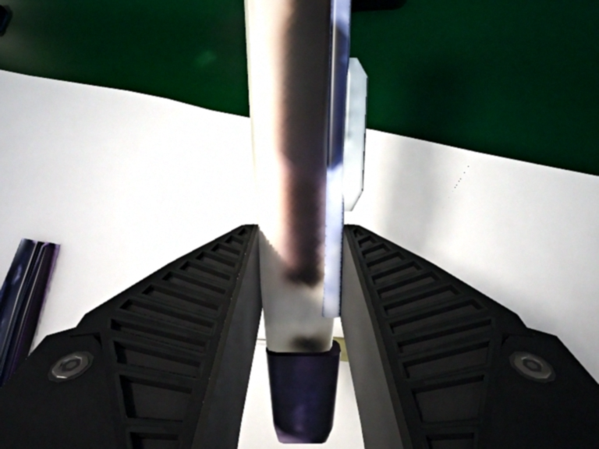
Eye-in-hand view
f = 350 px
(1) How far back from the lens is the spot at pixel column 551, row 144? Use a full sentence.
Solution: In camera coordinates, the spot at pixel column 551, row 144 has a depth of 19.6 cm.
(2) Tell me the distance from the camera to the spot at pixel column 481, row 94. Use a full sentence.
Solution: The spot at pixel column 481, row 94 appears at a camera distance of 21.3 cm.
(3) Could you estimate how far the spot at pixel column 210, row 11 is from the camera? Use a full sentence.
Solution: The z-distance from the camera to the spot at pixel column 210, row 11 is 29.1 cm.
